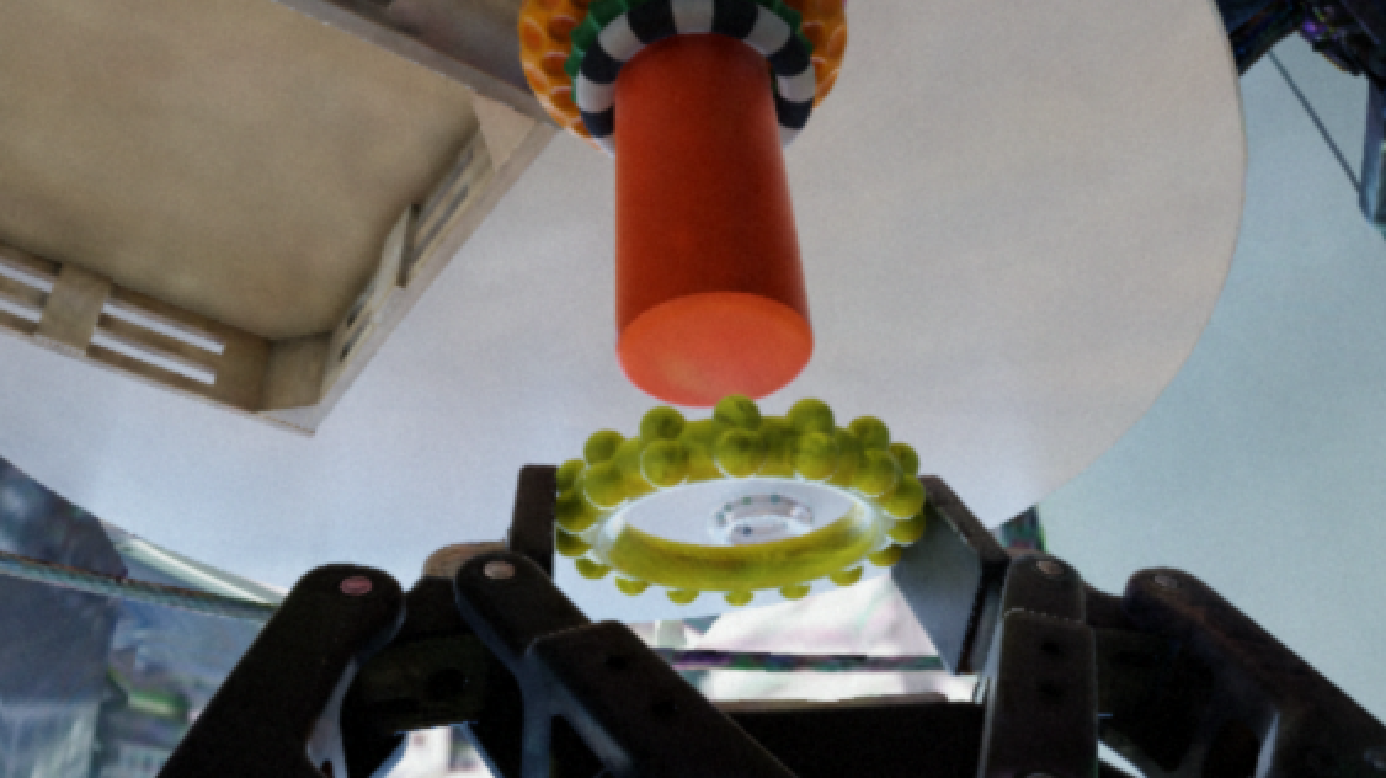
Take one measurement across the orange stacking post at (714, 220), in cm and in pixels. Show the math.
True size ≈ 3.7 cm
Edges: (616, 220), (794, 220)
Size in the image = 794 - 616 = 178 px
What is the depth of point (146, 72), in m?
0.342
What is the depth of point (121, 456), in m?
0.645
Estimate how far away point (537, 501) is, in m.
0.143
